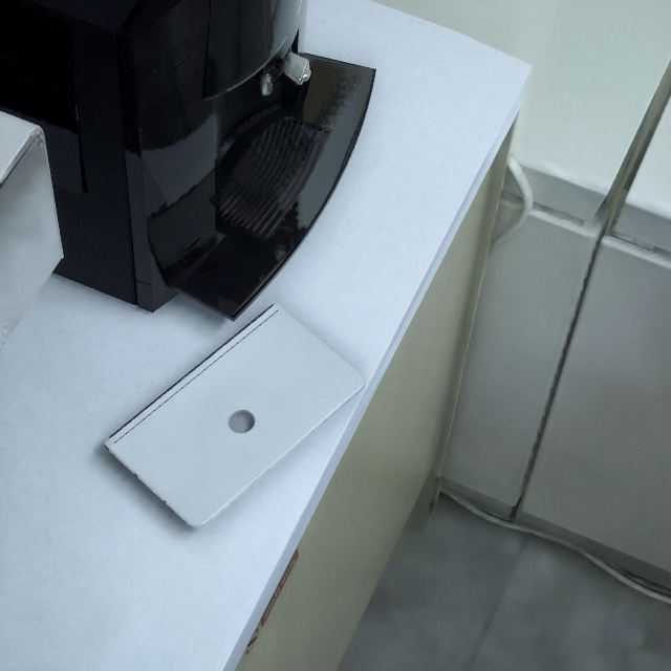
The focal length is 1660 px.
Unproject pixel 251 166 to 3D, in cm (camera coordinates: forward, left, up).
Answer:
(132.2, 6.7, 13.5)

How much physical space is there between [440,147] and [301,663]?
522 millimetres

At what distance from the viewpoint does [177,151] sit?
1147 mm

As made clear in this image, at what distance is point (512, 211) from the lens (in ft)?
5.261

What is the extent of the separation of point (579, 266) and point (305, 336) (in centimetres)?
46.5

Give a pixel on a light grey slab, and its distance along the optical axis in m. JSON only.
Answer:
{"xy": [226, 346], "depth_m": 1.241}

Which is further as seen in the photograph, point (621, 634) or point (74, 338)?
point (621, 634)

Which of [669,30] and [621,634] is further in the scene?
[621,634]

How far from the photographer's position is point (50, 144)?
115.0cm

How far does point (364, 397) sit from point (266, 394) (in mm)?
87

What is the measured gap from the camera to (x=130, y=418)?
1233 millimetres

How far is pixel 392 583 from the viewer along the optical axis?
2.102m

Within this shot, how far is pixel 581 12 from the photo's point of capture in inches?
65.25

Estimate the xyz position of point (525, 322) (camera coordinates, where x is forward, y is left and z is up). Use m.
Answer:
(1.736, -0.200, 0.014)

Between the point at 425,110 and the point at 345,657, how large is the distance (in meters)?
0.868

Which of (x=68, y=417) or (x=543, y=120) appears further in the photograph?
(x=543, y=120)

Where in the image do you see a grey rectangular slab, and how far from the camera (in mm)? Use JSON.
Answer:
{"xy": [173, 447], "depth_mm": 1193}

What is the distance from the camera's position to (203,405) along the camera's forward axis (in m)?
1.213

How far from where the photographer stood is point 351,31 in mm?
1456
